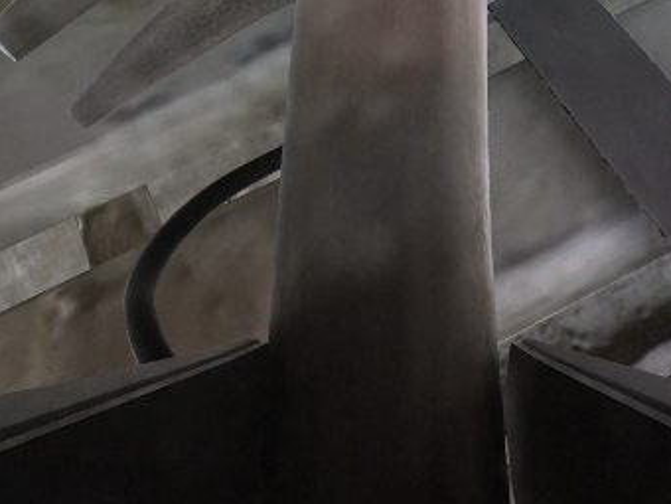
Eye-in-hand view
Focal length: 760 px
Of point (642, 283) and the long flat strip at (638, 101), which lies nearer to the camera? long flat strip at (638, 101)
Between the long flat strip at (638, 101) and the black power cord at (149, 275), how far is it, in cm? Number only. 12.0
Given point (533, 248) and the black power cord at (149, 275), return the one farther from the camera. point (533, 248)
